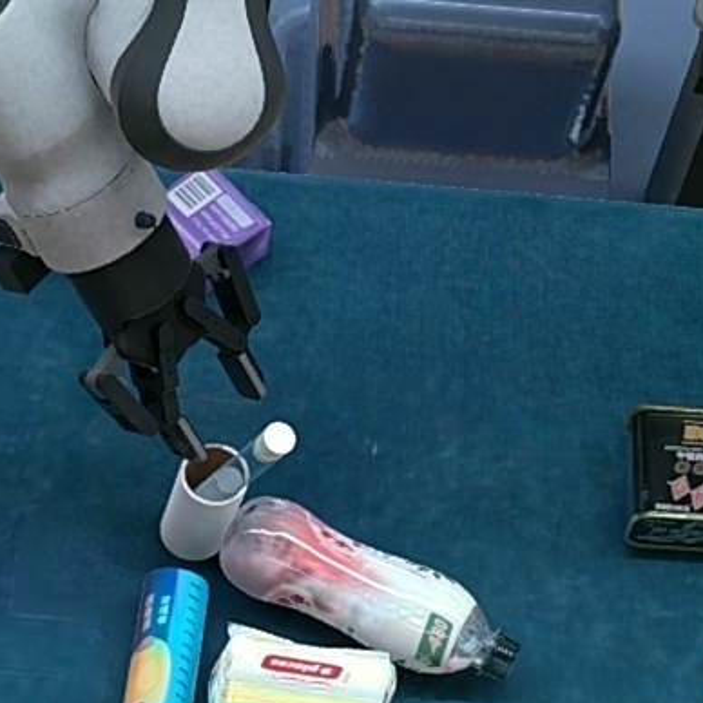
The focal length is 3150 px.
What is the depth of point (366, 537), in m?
2.210
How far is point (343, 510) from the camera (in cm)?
221.8
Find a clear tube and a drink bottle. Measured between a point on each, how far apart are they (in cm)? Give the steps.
Clear tube: at (243, 459), depth ≈ 204.5 cm
Drink bottle: at (430, 616), depth ≈ 211.4 cm
Difference across the image ≈ 16.2 cm
Depth difference = 211.4 − 204.5 = 6.9 cm
Distance = √(difference across the image² + depth difference²) = √(16.2² + 6.9²) = 17.6 cm
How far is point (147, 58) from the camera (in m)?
1.797
